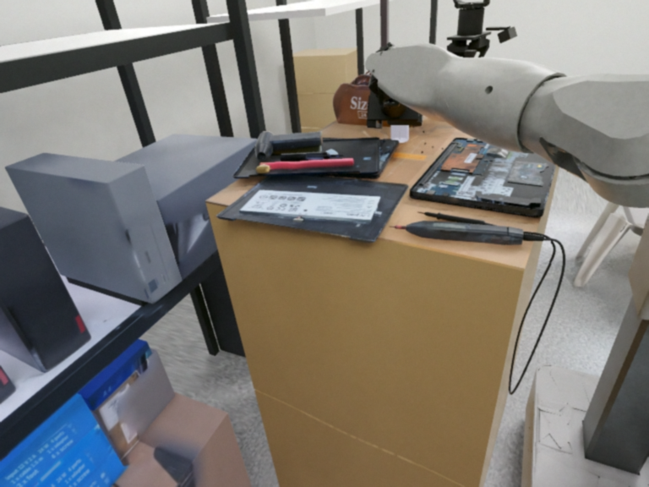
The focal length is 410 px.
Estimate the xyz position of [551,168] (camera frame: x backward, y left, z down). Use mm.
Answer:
(-730, -400, -132)

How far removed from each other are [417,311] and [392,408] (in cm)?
26.2

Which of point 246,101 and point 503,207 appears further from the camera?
point 246,101

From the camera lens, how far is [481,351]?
2.019ft

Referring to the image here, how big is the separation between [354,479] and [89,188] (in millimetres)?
874

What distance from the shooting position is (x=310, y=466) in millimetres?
1100

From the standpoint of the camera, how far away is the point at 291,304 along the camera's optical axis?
79.1 cm

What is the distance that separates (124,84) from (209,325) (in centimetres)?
99.8

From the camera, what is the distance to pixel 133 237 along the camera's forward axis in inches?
29.71

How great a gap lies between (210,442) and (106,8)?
1189 millimetres

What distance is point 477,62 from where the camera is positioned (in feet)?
1.759

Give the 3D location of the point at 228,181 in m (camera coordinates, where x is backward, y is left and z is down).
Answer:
(-1.029, 0.238, -0.154)

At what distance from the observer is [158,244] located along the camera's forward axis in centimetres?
81.1

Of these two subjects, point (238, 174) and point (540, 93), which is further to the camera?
point (238, 174)

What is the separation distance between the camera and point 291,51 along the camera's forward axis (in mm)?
1911

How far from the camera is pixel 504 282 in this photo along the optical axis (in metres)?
0.539

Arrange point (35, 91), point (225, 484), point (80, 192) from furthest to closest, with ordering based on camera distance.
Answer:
point (35, 91), point (225, 484), point (80, 192)

